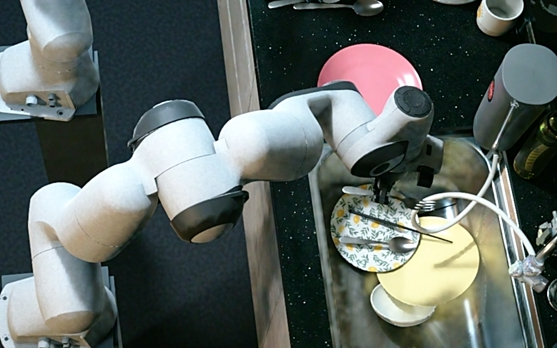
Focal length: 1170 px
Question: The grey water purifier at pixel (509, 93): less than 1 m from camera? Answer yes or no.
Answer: no

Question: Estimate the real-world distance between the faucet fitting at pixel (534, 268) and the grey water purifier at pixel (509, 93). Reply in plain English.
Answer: Close to 0.36 m.

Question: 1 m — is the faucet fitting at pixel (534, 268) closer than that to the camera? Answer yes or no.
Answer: no

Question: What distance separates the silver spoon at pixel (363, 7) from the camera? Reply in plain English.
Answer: It's 2.57 m away.

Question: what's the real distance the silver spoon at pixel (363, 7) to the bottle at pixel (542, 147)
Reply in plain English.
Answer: 0.53 m or so.

